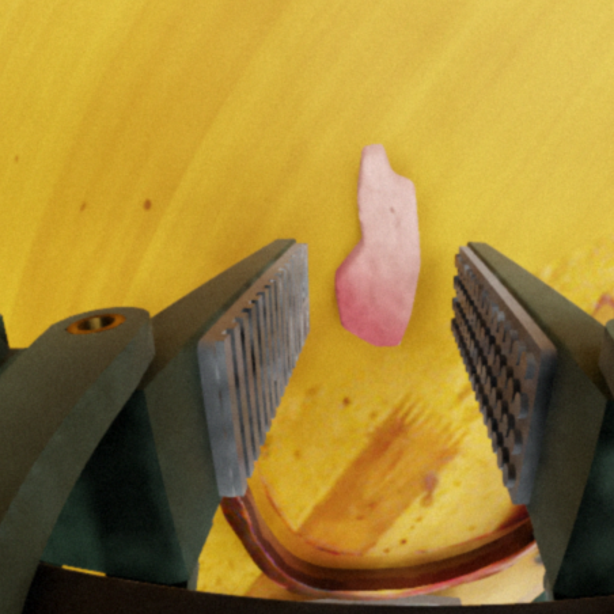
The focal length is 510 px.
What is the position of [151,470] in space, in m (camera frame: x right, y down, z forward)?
(-0.015, 0.015, 0.045)

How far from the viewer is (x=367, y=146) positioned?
0.141m

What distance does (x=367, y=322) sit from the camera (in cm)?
15.1

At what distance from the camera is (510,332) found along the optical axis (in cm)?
6.1

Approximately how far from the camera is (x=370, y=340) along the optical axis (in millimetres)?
154

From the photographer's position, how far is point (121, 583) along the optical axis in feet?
0.070

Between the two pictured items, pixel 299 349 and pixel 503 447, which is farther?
pixel 299 349

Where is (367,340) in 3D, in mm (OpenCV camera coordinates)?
(18, 10, 154)

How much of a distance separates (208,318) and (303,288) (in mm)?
55

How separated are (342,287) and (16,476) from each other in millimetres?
130

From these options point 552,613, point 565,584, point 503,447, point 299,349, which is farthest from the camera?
point 299,349

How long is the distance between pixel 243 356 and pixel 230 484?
0.017m

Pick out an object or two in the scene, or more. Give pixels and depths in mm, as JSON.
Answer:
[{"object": "brown strap", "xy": [393, 587], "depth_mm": 173}, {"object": "flat pink scrap", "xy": [390, 231], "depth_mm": 142}]

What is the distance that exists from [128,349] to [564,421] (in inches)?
1.69

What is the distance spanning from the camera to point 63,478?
27mm

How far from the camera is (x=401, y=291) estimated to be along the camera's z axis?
0.146 m

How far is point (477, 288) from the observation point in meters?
0.085

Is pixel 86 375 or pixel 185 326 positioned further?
pixel 185 326
